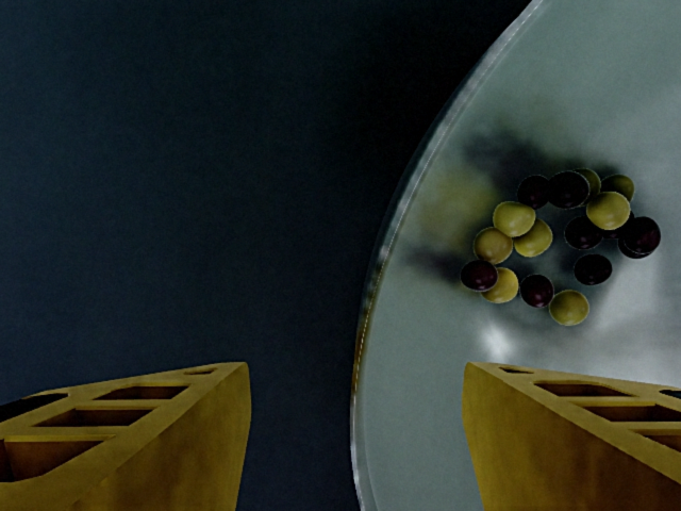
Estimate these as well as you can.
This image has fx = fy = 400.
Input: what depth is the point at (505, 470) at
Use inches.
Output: 2.5 in.
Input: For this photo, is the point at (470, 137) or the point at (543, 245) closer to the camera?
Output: The point at (470, 137).
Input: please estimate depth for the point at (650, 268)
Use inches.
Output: 7.0 in.
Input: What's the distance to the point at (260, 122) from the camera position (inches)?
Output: 5.7 in.
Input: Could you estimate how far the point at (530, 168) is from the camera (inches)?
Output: 6.3 in.
